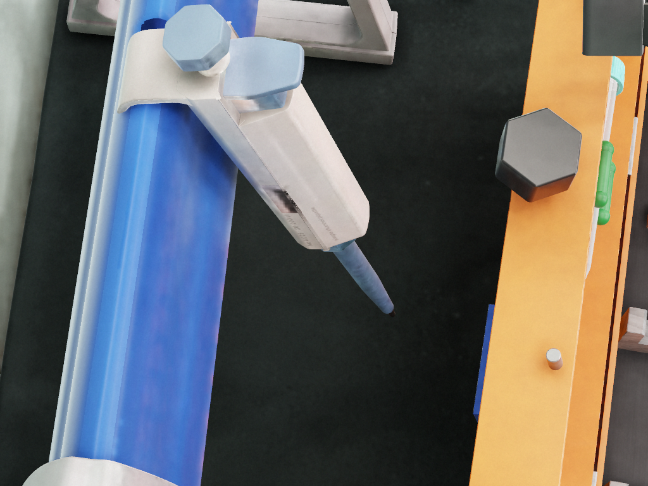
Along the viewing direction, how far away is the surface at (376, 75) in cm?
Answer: 70.6
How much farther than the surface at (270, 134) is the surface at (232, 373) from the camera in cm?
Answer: 23.5
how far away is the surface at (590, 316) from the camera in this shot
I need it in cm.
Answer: 62.7
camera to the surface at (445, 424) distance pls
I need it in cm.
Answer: 64.8
